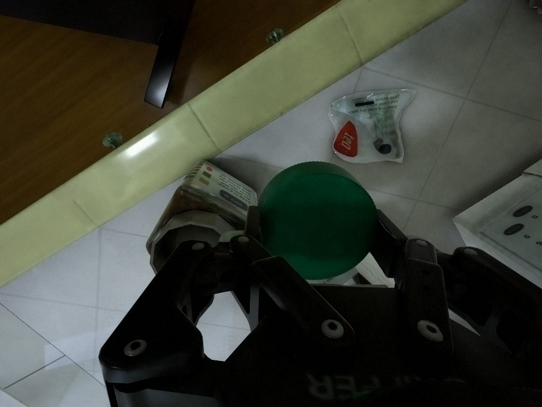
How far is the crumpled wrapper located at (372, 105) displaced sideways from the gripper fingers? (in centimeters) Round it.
right by 8

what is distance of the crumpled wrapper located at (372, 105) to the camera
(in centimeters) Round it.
27

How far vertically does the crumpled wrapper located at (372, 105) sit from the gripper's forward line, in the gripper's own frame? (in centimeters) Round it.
up by 6

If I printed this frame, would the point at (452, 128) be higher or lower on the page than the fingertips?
higher

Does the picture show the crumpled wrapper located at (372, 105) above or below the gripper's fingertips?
above

